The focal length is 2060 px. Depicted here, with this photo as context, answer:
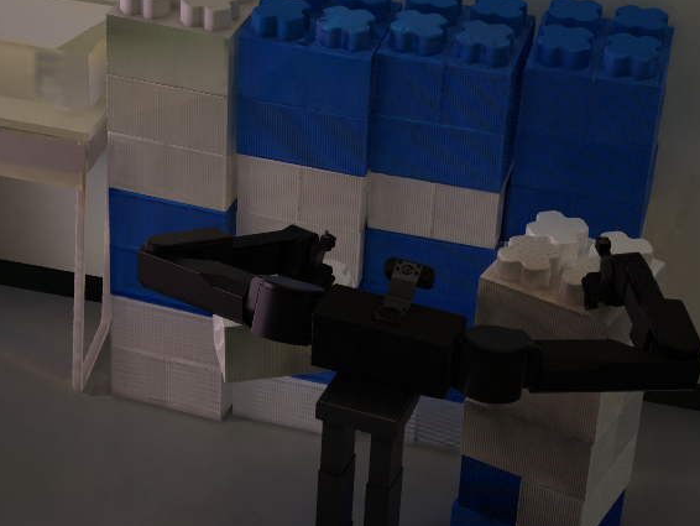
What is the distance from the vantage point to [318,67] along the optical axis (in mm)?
4552

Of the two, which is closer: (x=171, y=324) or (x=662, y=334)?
(x=662, y=334)

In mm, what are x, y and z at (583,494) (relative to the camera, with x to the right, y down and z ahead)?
(503, 499, 4448)

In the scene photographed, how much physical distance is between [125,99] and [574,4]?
104.7 cm

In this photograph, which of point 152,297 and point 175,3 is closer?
point 175,3

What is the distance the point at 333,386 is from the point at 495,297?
0.696 m

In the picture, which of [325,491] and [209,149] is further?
[209,149]

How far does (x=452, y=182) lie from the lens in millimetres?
4660

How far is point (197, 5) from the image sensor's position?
4.571 m

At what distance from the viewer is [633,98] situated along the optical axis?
4.491m

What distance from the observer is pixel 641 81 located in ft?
14.690

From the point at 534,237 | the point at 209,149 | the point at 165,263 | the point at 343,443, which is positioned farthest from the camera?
the point at 209,149

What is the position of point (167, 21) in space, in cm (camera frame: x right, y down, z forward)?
(-40.8, -53.9, 461.1)

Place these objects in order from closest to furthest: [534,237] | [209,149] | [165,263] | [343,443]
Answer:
[343,443]
[165,263]
[534,237]
[209,149]

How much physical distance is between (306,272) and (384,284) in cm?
61.6

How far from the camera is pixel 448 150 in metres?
4.617

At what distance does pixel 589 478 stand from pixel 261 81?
3.734ft

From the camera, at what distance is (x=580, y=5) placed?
466.4 cm

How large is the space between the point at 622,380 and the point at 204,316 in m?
1.485

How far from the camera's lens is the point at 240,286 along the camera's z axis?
386.2 cm

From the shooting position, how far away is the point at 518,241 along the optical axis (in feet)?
14.265

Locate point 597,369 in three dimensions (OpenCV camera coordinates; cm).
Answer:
(44.8, 19.2, 372.5)

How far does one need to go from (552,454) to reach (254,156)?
3.181ft
